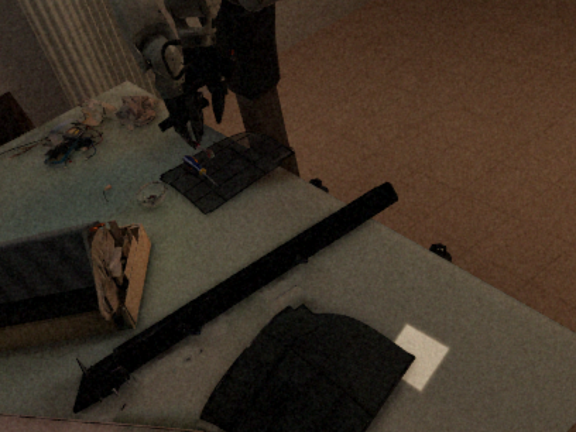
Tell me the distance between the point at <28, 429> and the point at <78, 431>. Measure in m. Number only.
0.110

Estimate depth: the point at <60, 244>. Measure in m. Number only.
1.068

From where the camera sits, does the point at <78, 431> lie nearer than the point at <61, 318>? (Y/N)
Y

